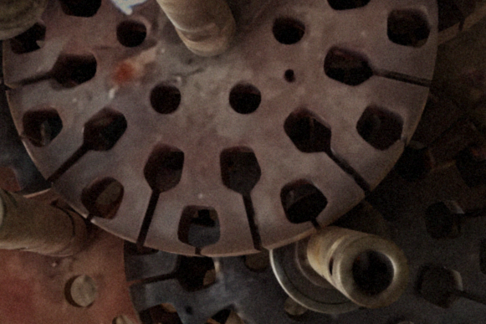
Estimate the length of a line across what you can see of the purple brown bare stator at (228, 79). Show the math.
Physical size ≈ 13.5 cm
Edge pixels: (4, 79), (431, 79)
Size in the image = 431 − 4 = 427 px
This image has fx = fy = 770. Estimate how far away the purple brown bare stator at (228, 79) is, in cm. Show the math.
Depth = focal length × physical size / size in the image = 770 × 13.5 / 427 = 24.3 cm
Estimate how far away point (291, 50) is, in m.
0.234
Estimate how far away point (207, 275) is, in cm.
31.7
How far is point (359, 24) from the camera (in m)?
0.232
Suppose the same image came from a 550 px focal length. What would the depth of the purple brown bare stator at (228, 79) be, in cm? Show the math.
Depth = focal length × physical size / size in the image = 550 × 13.5 / 427 = 17.4 cm
